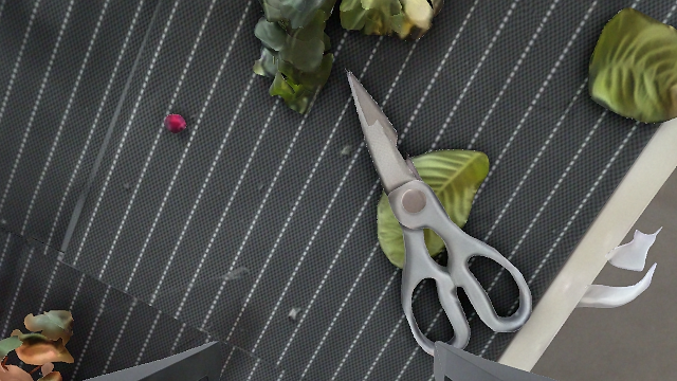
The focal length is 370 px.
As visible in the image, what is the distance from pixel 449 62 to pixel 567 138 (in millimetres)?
87

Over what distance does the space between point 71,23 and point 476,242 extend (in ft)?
0.94

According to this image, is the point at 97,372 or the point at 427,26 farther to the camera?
the point at 97,372

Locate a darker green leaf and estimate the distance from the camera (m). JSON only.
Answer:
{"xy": [641, 40], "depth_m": 0.210}

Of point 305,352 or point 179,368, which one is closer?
point 179,368

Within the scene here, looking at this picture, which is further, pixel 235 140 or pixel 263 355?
pixel 263 355

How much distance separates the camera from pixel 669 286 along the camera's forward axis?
108.5 cm

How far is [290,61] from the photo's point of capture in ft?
0.70

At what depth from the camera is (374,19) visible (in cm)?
21.0

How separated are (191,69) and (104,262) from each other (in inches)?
5.87

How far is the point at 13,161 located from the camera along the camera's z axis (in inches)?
9.76

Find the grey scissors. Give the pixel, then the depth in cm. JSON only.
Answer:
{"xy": [424, 210], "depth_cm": 22.0}

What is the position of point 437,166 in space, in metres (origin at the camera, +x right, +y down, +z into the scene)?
(0.062, -0.015, 0.229)

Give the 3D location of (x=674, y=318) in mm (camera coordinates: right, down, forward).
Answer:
(1013, 384, 1101)

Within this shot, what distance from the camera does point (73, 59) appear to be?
0.766 feet

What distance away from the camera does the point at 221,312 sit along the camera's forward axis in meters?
0.26

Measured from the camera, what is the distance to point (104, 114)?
239 millimetres

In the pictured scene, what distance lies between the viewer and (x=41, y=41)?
23.2cm

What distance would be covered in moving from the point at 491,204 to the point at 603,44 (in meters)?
0.11

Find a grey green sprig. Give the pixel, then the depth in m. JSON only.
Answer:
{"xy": [288, 42], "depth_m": 0.208}
